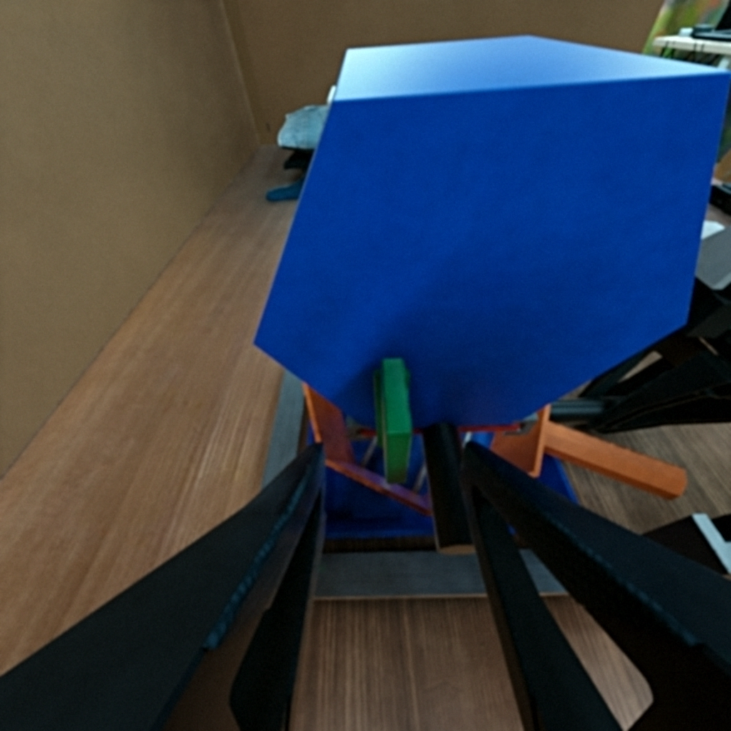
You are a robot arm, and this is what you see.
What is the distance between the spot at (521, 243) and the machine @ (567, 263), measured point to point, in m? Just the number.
0.014
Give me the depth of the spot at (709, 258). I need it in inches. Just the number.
4.4
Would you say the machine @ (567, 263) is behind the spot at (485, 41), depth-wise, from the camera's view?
no
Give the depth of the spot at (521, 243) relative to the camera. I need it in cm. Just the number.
7.1
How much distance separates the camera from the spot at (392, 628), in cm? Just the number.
15.7
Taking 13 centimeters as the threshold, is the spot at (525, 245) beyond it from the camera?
no
